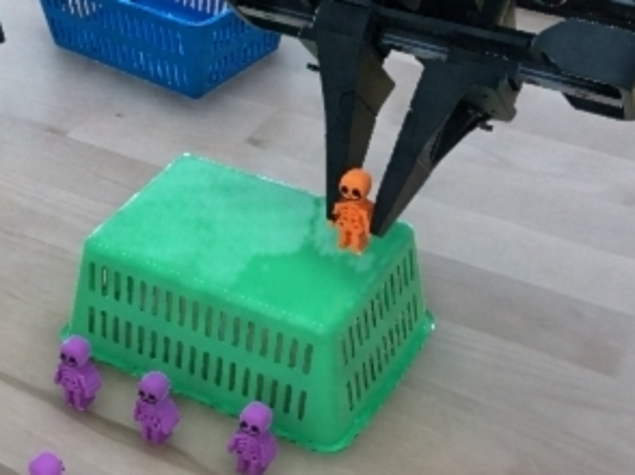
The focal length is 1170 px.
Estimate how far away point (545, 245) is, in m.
0.622
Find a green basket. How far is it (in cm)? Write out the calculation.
Location: (245, 229)
Edges: (99, 227), (414, 360)
Size in the image = sqrt((414 - 99)^2 + (360 - 227)^2) = 342 px
Actual size ≈ 16.0 cm
Distance = focal length * actual size / size in the image = 1170 * 16.0 / 342 = 54.7 cm
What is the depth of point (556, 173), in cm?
67.3
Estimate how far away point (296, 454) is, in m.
0.511
